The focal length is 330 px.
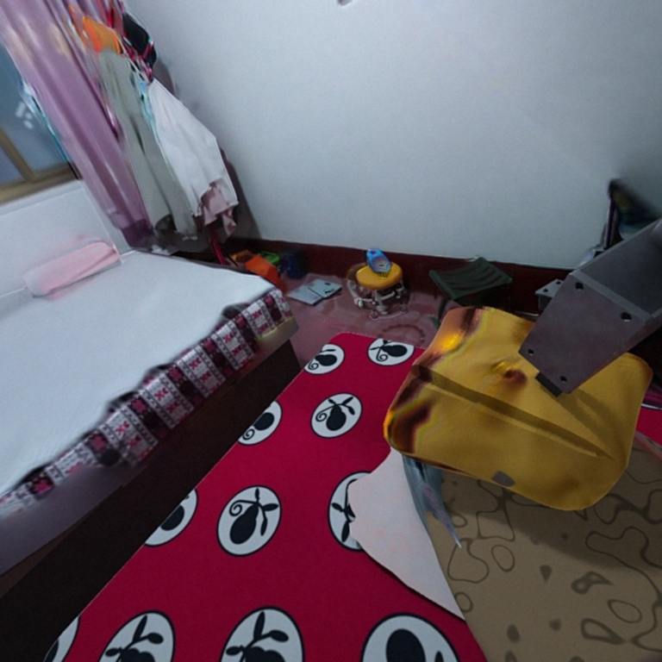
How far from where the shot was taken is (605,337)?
0.620ft

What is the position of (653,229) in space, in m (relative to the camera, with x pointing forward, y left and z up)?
(0.204, -0.197, 0.062)

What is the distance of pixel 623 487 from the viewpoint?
15.34 inches

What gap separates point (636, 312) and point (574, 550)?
32.6cm

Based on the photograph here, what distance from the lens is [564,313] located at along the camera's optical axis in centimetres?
20.5

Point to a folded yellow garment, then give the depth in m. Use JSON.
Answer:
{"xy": [474, 371], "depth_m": 0.375}

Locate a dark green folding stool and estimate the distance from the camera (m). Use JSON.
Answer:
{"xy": [468, 271], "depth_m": 1.499}

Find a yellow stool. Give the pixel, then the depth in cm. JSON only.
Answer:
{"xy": [370, 278], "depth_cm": 180.1}

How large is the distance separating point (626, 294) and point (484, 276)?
137.5 cm

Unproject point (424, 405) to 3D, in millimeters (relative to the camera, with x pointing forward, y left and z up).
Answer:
(386, -108, -86)

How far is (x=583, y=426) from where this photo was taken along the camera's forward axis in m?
0.317

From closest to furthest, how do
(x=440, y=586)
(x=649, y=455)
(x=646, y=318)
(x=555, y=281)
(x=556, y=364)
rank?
(x=646, y=318) → (x=556, y=364) → (x=555, y=281) → (x=649, y=455) → (x=440, y=586)

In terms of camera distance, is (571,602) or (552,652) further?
(571,602)

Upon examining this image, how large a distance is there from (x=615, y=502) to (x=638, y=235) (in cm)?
34.1

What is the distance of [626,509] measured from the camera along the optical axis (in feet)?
1.227

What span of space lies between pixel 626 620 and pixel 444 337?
310 millimetres

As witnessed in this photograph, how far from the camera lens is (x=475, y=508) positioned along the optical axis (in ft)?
1.350

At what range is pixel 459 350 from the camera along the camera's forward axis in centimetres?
39.1

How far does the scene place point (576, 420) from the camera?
32.0cm

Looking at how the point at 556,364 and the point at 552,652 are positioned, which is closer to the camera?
the point at 556,364
